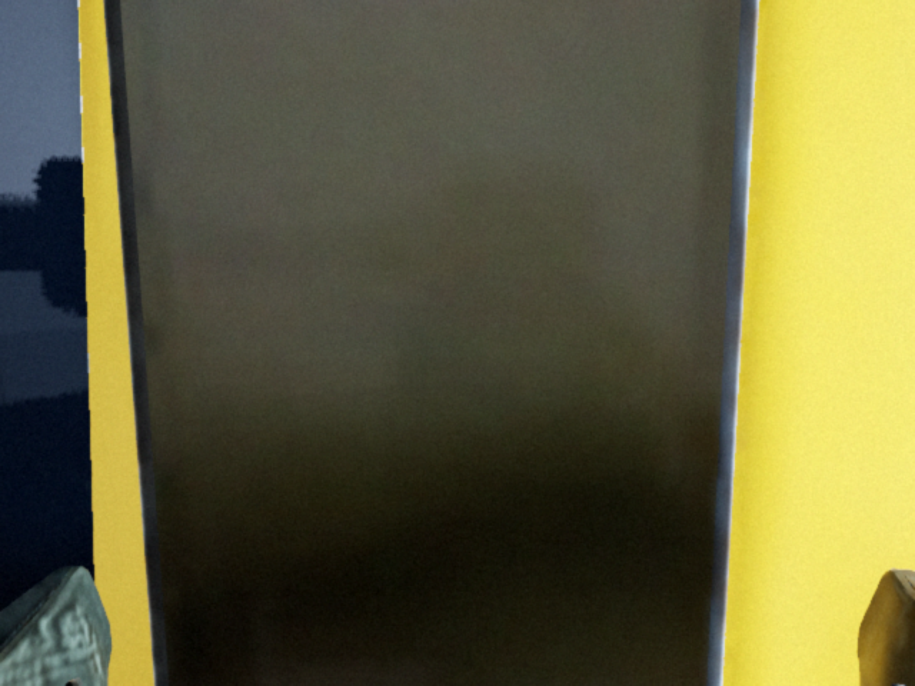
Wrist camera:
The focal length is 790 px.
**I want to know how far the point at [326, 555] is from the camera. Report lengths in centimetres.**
10.6

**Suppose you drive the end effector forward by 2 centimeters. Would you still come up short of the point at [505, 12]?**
Yes.

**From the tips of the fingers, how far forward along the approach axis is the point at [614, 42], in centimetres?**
3.8

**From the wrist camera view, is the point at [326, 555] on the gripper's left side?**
Yes.

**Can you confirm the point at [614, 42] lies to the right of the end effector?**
Yes.

